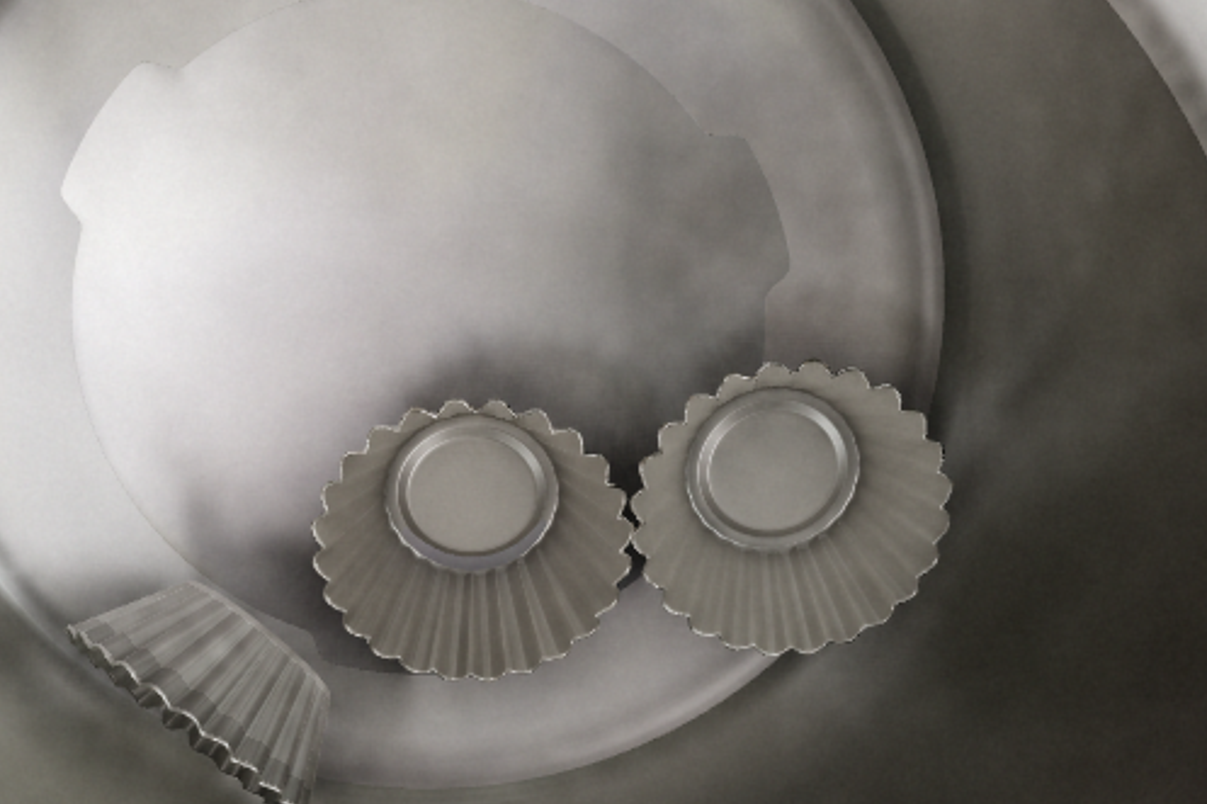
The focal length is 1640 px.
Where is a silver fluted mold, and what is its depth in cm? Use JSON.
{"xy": [739, 506], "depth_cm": 29.3}
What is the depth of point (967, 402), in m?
0.277
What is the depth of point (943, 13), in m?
0.222
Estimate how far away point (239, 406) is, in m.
0.285
